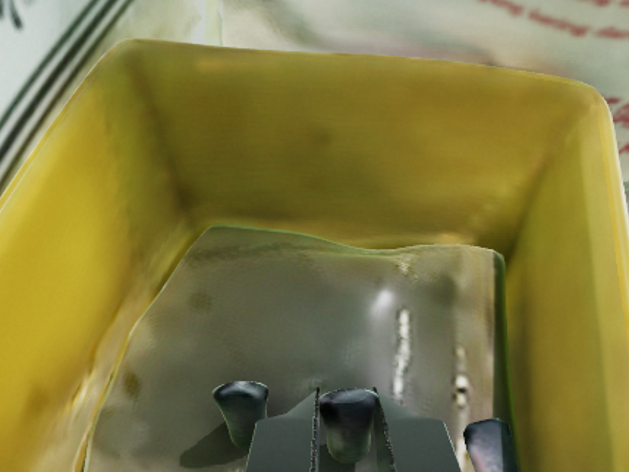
Question: Which has the lower depth value, the spot at pixel (x=87, y=246) or the small dark cylinder located at (x=340, y=422)?
(A) the spot at pixel (x=87, y=246)
(B) the small dark cylinder located at (x=340, y=422)
Answer: (B)

Question: Which has the lower depth value, the spot at pixel (x=355, y=223) or the spot at pixel (x=76, y=421)?
(A) the spot at pixel (x=76, y=421)
(B) the spot at pixel (x=355, y=223)
Answer: (A)

Question: Which has the lower depth value, the spot at pixel (x=601, y=340) or the spot at pixel (x=299, y=110)?
(A) the spot at pixel (x=601, y=340)
(B) the spot at pixel (x=299, y=110)
Answer: (A)

Question: Which has the lower depth value, the spot at pixel (x=596, y=8) or the spot at pixel (x=232, y=277)?
(A) the spot at pixel (x=232, y=277)
(B) the spot at pixel (x=596, y=8)
Answer: (B)

Question: Checking: how far is the spot at pixel (x=76, y=421) from the small dark cylinder located at (x=340, y=422)?
(A) 5.2cm
(B) 9.2cm
Answer: (B)

Question: Work out how far the spot at pixel (x=601, y=340) is from the spot at pixel (x=299, y=110).
(A) 7.6cm
(B) 11.8cm
Answer: (B)

